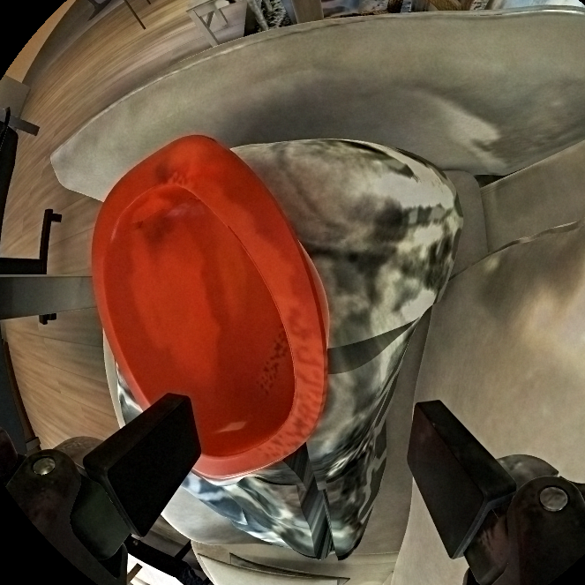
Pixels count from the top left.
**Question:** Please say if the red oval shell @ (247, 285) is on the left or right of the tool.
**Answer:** left

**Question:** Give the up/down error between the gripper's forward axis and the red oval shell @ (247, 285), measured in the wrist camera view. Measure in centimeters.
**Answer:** up: 3.3 centimetres

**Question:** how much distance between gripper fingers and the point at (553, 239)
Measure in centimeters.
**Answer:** about 17.6 centimetres

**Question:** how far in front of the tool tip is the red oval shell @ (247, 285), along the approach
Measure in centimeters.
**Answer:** about 15.4 centimetres

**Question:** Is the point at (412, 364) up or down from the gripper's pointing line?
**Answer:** down

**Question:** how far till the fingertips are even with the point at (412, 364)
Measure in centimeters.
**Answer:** about 33.0 centimetres

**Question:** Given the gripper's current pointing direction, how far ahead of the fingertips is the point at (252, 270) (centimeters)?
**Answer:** about 15.2 centimetres

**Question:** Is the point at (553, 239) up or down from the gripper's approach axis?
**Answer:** up

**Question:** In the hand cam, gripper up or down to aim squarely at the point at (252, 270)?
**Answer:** up

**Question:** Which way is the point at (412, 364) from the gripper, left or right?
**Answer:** right

